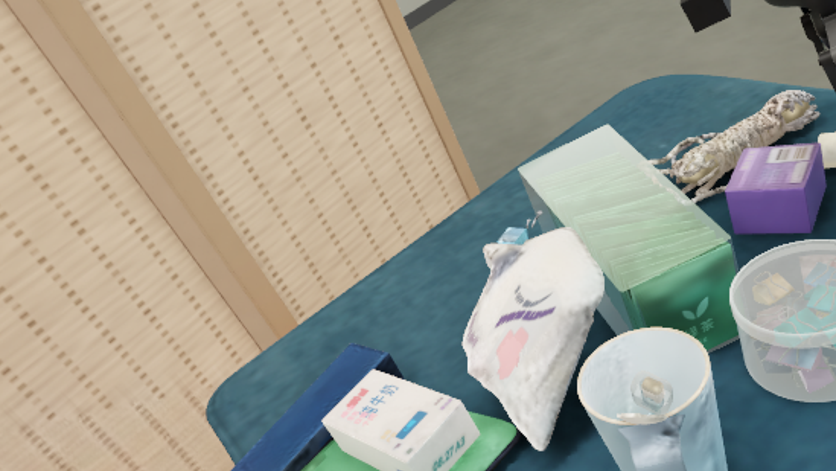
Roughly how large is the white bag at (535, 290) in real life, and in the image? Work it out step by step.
Physical size ≈ 13.6 cm
Edges: (497, 397), (558, 228)
Apparent size = √((558 - 497)² + (397 - 228)²) = 180 px
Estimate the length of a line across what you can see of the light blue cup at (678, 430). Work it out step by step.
Physical size ≈ 7.0 cm
Edges: (618, 465), (717, 408)
Apparent size = √((717 - 618)² + (465 - 408)²) = 114 px
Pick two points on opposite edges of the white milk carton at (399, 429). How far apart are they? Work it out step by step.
Physical size ≈ 7.5 cm
Edges: (379, 470), (421, 385)
Apparent size = √((421 - 379)² + (470 - 385)²) = 95 px
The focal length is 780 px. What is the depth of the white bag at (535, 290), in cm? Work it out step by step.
Depth = focal length × physical size / apparent size = 780 × 13.6 / 180 = 58.9 cm
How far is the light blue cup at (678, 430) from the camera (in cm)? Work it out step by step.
Depth = focal length × physical size / apparent size = 780 × 7.0 / 114 = 47.9 cm
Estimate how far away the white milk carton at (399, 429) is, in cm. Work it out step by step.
Depth = focal length × physical size / apparent size = 780 × 7.5 / 95 = 61.6 cm
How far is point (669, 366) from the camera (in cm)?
50.7
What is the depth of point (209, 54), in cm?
110.8
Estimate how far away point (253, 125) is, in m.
1.174
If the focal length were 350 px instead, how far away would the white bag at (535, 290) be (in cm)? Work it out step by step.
Depth = focal length × physical size / apparent size = 350 × 13.6 / 180 = 26.4 cm
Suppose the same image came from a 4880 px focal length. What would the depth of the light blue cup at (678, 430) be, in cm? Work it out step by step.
Depth = focal length × physical size / apparent size = 4880 × 7.0 / 114 = 299.6 cm
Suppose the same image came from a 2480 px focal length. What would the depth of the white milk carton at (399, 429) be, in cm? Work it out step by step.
Depth = focal length × physical size / apparent size = 2480 × 7.5 / 95 = 195.8 cm
